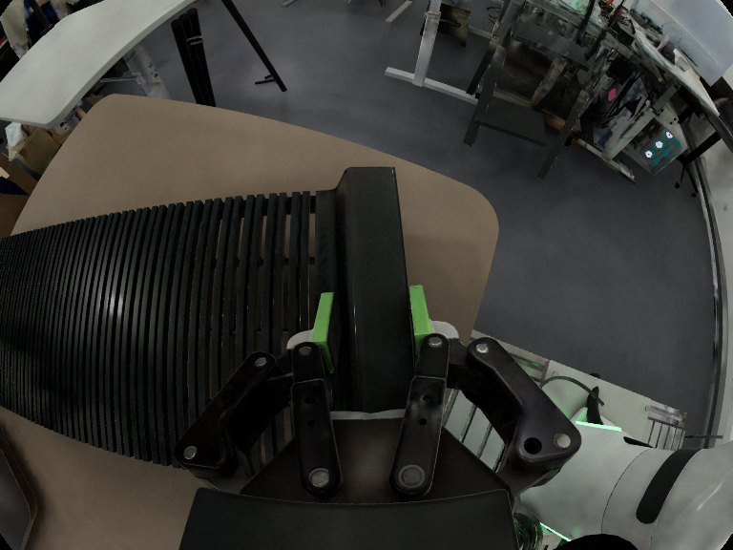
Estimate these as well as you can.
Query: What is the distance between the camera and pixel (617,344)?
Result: roughly 113.3 cm
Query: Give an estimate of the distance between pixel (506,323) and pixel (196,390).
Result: roughly 119.5 cm
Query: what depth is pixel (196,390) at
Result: roughly 15.4 cm
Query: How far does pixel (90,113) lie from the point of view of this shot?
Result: roughly 29.5 cm
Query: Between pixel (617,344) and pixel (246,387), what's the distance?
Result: roughly 166.2 cm
